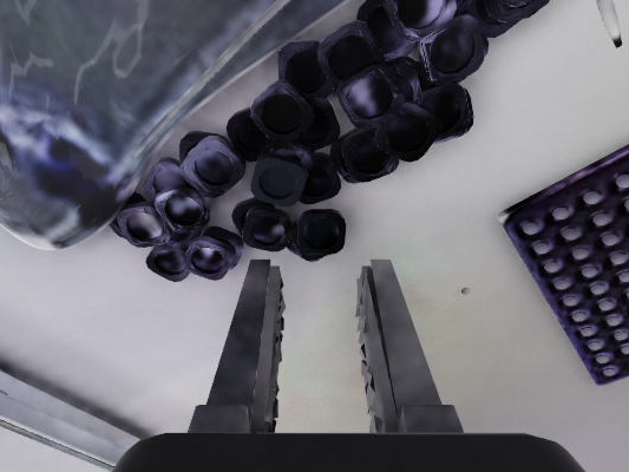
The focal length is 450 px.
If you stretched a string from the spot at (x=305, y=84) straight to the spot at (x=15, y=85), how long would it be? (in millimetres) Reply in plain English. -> The spot at (x=305, y=84) and the spot at (x=15, y=85) are 54 millimeters apart.
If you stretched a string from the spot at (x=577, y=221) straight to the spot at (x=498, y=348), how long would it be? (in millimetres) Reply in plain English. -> The spot at (x=577, y=221) and the spot at (x=498, y=348) are 49 millimeters apart.
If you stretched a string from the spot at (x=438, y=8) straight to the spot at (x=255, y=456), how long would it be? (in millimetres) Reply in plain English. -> The spot at (x=438, y=8) and the spot at (x=255, y=456) are 84 millimeters apart.
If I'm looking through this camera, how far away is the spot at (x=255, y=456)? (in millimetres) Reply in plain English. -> The camera's distance to the spot at (x=255, y=456) comes out to 21 millimeters.
